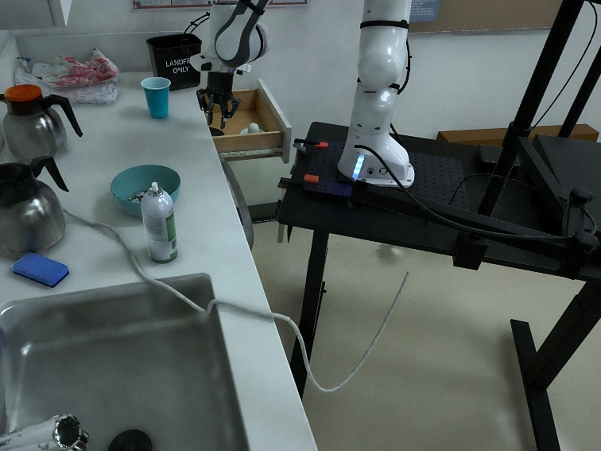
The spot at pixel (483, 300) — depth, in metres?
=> about 2.25 metres
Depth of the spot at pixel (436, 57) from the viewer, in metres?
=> about 2.27 metres
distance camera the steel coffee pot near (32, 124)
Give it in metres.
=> about 1.24 metres
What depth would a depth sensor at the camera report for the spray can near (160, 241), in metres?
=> about 0.99 metres
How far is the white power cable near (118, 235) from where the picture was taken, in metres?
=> about 1.07 metres
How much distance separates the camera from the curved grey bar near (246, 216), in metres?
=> about 1.31 metres
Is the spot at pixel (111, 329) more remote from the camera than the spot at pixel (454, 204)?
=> nope
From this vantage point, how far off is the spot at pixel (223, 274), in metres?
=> about 1.02 metres
